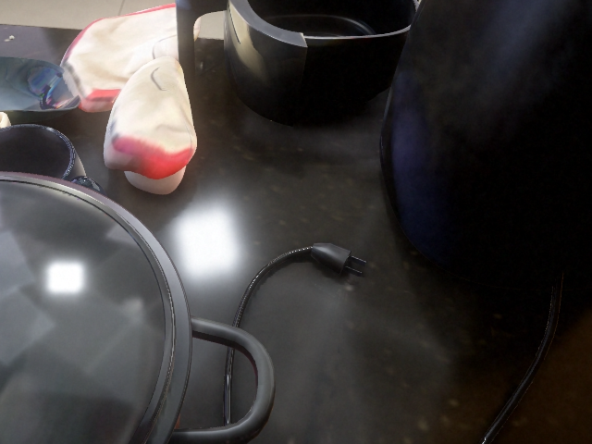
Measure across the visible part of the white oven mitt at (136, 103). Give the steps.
Physical span ~ 9.8 cm
Endpoints: (88, 111), (187, 95)
Apparent span = sqrt((187 - 88)**2 + (111 - 95)**2) = 100 px
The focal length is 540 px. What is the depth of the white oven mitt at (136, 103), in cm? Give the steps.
Distance from the camera = focal length * physical span / apparent span = 540 * 9.8 / 100 = 52.9 cm
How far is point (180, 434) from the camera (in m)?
0.227
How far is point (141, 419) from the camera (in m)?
0.209
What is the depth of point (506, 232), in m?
0.372
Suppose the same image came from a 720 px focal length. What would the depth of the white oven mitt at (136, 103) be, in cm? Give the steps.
Distance from the camera = focal length * physical span / apparent span = 720 * 9.8 / 100 = 70.6 cm
